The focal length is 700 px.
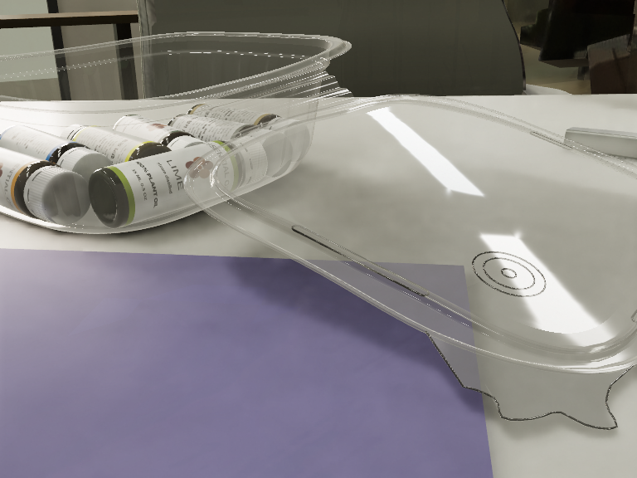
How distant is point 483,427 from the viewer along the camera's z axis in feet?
0.49

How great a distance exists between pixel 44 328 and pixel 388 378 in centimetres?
9.9

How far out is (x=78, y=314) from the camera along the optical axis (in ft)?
0.67

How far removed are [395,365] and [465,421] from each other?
2.7 cm

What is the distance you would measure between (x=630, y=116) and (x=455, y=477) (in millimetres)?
395

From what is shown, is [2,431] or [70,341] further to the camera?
[70,341]

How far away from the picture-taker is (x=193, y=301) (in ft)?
0.69

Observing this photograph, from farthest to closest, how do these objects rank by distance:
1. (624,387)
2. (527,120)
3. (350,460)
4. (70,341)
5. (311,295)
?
(527,120), (311,295), (70,341), (624,387), (350,460)

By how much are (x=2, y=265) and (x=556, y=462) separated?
0.620ft

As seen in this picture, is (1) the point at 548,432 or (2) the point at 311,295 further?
(2) the point at 311,295

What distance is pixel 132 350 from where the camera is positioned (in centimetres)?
18.4

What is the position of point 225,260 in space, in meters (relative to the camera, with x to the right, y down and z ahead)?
(-0.032, 0.008, 0.240)

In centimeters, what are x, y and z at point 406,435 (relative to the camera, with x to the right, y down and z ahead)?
(1.9, 4.2, 14.9)

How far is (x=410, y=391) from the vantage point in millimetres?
164

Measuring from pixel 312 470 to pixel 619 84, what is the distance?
2.13 m

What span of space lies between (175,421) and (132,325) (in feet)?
0.16

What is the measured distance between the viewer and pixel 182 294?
216 millimetres

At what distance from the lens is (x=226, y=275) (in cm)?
22.9

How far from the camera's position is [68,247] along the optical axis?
26.0 centimetres

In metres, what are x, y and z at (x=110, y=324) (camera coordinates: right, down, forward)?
(-0.059, 0.024, 0.199)

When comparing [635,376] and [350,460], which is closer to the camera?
[350,460]

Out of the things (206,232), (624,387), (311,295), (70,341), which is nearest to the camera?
(624,387)

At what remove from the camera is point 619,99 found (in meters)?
0.52
